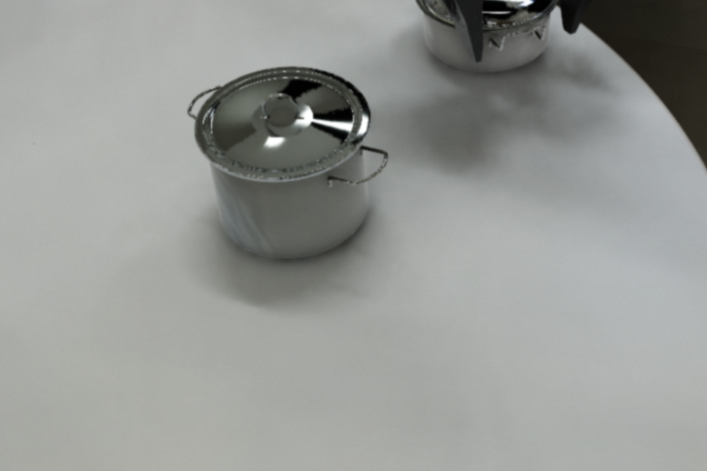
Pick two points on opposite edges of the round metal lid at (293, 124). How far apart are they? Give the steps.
Actual size ≈ 10.0 cm
Edge pixels: (194, 124), (370, 124)
Size in pixels = 370 − 194 = 176 px
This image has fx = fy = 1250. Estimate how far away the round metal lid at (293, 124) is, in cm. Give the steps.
Depth = focal length × actual size ÷ size in pixels = 1250 × 10.0 ÷ 176 = 71.0 cm
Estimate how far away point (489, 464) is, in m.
0.619
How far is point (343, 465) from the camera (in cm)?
62.0
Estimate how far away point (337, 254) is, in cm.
73.0
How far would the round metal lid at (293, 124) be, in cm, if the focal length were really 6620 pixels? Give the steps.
Depth = focal length × actual size ÷ size in pixels = 6620 × 10.0 ÷ 176 = 376.1 cm
